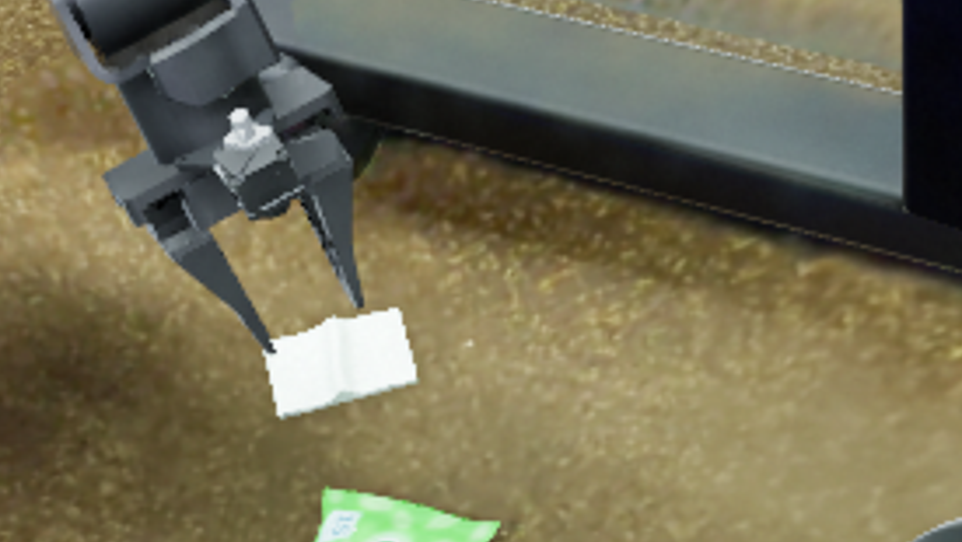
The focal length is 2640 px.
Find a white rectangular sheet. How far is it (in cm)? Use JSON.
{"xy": [383, 354], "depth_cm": 141.2}
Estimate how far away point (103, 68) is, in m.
1.112
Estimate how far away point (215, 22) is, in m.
1.107
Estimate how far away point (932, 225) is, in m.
1.318
